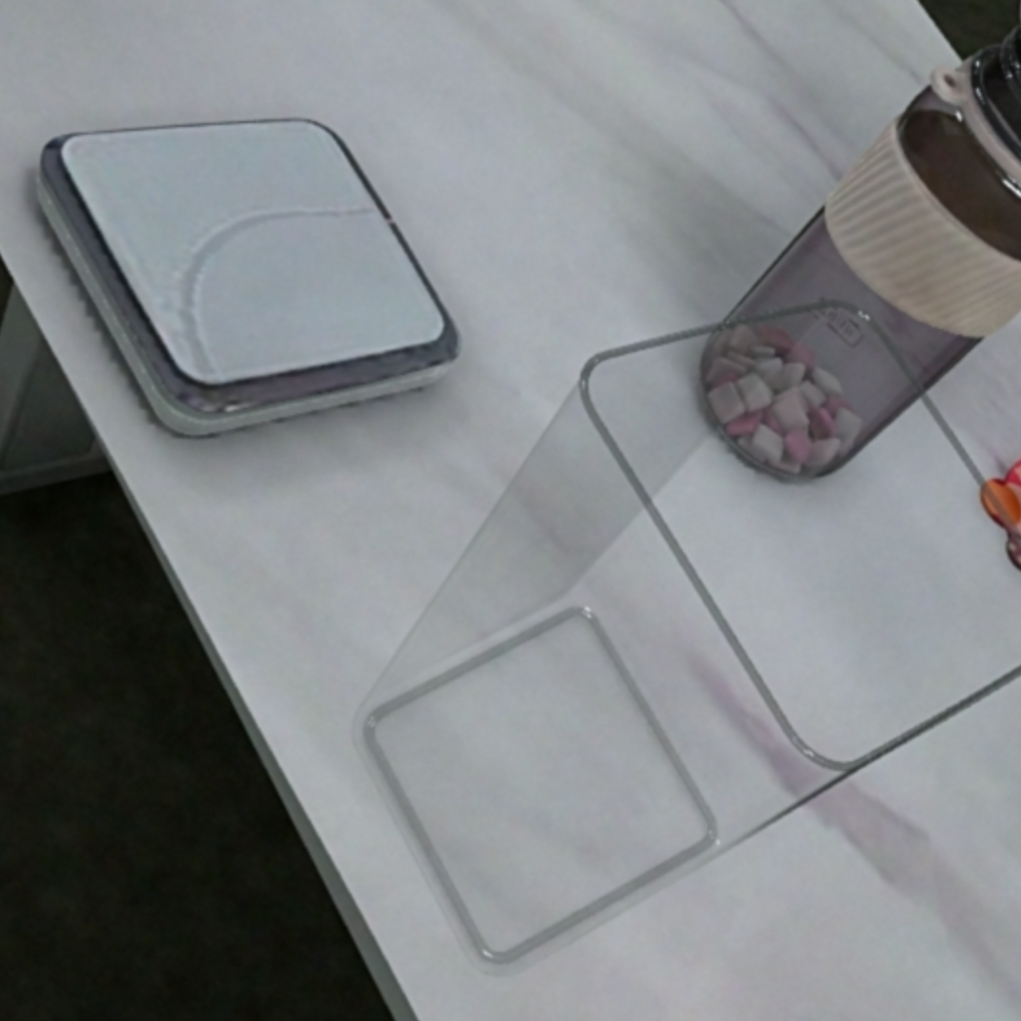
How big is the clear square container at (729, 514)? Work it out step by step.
True size ≈ 20.2 cm
Edges: (371, 777), (951, 429)
Size in pixels = √((951 − 371)² + (777 − 429)²) = 676 px
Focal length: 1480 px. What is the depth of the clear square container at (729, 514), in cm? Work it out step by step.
Distance = focal length × true size / size in pixels = 1480 × 20.2 / 676 = 44.2 cm
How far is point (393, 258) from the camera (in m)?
0.541
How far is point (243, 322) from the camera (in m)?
0.492
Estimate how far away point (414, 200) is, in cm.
60.1
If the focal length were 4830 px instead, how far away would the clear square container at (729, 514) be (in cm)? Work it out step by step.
Distance = focal length × true size / size in pixels = 4830 × 20.2 / 676 = 144.3 cm
